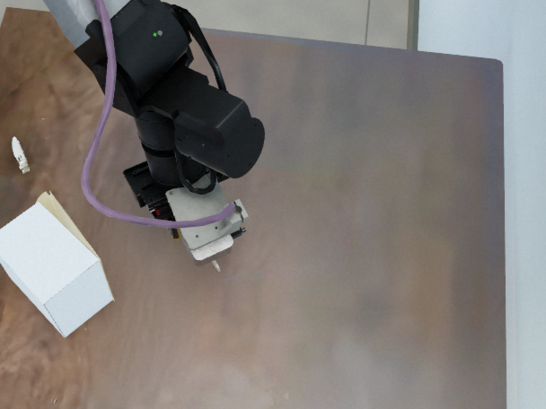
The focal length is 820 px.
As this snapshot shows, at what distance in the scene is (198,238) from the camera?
30.33 inches

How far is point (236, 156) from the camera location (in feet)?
2.337

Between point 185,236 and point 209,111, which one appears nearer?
point 209,111

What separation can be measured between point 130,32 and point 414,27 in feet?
4.324

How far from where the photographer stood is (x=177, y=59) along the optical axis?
717mm

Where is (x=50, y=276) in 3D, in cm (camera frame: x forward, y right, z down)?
(76.3, -20.9, 6.8)

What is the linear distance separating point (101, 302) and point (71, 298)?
6.0 cm

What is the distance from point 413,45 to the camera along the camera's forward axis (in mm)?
1866

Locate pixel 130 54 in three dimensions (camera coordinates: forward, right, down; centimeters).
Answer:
(67.3, -11.6, -12.2)

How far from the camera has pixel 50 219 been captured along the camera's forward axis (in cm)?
79.1

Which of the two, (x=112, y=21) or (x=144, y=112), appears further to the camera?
(x=144, y=112)

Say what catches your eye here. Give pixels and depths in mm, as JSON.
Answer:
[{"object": "white box", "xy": [46, 230], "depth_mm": 785}]

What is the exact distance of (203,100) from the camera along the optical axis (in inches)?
27.58

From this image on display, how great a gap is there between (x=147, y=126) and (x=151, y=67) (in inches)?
2.92

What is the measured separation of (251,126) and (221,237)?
120 mm

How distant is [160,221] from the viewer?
2.206ft

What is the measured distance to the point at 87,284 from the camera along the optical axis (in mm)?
790

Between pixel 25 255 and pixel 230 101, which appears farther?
pixel 25 255
